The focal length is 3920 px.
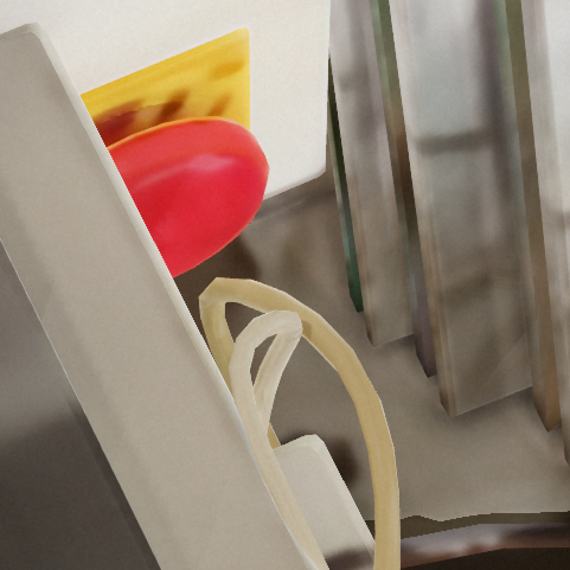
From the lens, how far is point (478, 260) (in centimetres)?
152.1

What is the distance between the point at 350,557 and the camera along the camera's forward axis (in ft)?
2.694

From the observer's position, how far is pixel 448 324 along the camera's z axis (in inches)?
60.60

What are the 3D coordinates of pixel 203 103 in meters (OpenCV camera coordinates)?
(-0.020, -0.045, 0.975)

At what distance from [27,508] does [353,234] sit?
808mm

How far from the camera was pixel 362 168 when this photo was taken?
1.522 metres

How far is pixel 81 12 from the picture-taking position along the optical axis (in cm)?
91.2

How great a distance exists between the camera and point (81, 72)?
3.078ft

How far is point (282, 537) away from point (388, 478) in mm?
24

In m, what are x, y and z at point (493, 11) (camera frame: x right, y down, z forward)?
(0.076, -0.100, 1.434)

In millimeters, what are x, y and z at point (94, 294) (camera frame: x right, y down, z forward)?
(-39, 2, 801)

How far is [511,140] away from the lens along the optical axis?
4.843ft

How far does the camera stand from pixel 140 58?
0.945m

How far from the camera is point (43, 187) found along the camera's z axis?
2.661ft
